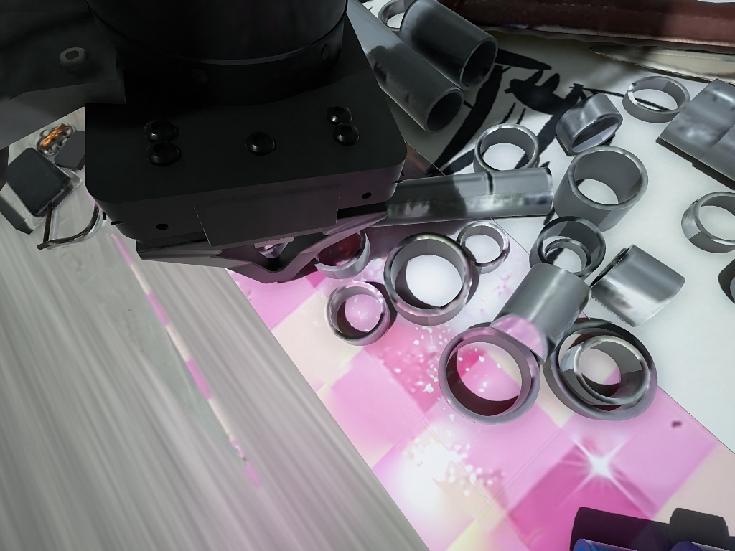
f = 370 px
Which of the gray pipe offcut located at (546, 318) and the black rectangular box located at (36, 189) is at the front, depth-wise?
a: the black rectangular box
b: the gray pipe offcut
b
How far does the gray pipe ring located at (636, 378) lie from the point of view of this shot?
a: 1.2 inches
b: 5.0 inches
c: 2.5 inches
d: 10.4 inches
b
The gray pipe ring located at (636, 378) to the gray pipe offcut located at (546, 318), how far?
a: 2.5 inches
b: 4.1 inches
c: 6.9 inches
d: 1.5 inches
d
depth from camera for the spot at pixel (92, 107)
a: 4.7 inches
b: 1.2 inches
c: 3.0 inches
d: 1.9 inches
c
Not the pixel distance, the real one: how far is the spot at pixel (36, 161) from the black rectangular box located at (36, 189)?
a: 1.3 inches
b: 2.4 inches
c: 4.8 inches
b
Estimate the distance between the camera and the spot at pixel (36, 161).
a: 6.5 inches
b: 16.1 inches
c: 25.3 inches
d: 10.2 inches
c
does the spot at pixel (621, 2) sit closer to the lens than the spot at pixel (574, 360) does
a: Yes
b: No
b
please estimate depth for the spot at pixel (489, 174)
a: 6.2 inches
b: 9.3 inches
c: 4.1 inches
a
